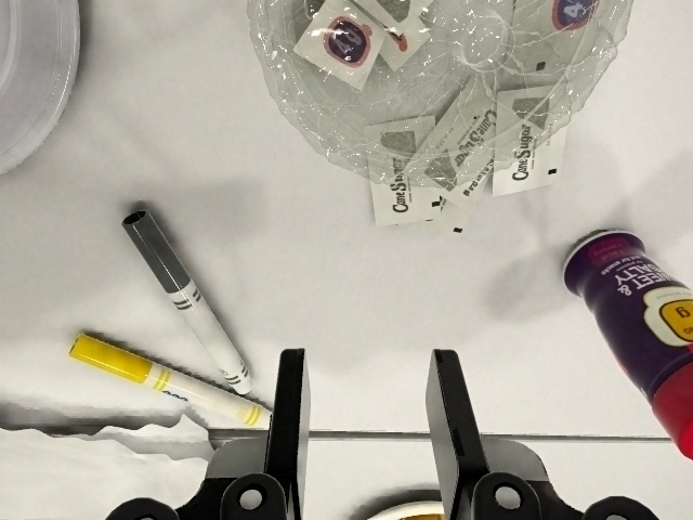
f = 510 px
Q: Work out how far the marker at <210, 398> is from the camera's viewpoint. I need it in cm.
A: Estimated at 33.1 cm.
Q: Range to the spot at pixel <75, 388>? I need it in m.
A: Looks like 0.334 m.
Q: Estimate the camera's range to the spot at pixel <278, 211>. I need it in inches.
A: Its depth is about 10.6 in.
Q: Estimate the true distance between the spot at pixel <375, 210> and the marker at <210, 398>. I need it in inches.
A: Estimated: 6.6 in.
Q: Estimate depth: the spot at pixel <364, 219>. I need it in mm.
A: The camera is 277 mm from the spot at pixel <364, 219>.
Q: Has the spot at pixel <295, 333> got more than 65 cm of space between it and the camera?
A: No.
